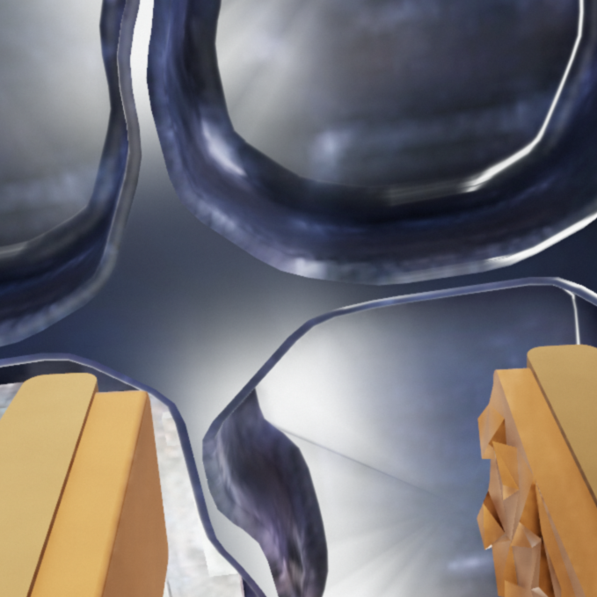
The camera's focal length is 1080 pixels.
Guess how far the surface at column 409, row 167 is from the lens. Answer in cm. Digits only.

12.5

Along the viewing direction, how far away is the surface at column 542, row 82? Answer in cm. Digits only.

12.2

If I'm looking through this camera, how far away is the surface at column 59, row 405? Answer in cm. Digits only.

6.0

